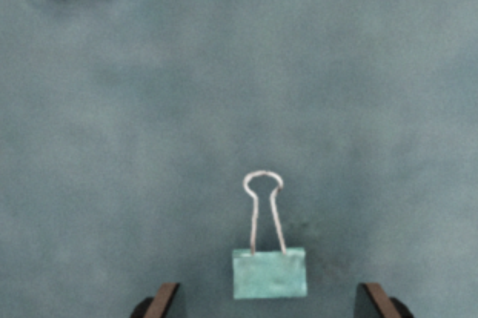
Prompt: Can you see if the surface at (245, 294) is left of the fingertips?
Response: yes

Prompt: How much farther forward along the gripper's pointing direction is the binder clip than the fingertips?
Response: roughly 18 mm

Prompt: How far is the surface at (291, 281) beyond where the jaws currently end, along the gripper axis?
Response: roughly 16 mm

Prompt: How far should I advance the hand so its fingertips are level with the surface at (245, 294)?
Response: roughly 14 mm

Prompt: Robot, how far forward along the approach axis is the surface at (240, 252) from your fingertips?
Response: roughly 21 mm

